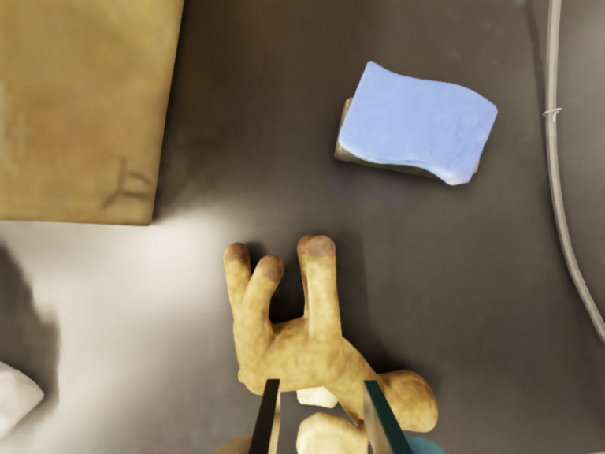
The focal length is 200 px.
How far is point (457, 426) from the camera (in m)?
0.201
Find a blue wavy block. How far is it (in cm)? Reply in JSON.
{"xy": [402, 132], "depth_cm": 15.7}
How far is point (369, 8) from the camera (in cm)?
21.0
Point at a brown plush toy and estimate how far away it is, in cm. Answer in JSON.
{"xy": [278, 351], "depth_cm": 15.4}
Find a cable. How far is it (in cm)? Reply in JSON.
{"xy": [554, 46], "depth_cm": 17.1}
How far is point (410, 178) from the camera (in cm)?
20.6
